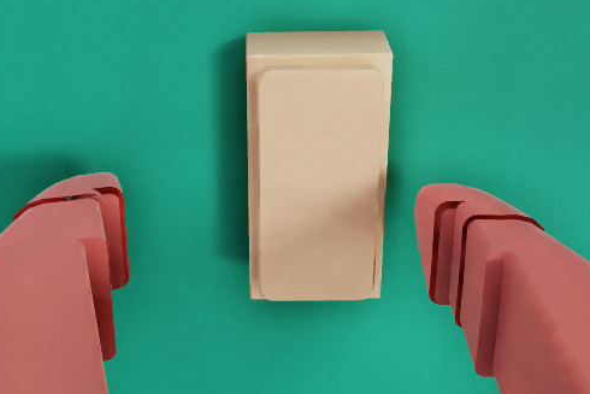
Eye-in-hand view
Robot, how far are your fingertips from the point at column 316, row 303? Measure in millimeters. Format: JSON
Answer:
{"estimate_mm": 25}
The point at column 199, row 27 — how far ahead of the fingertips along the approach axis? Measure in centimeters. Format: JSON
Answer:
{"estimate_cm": 1.1}
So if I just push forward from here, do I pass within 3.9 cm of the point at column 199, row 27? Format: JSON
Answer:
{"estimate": true}
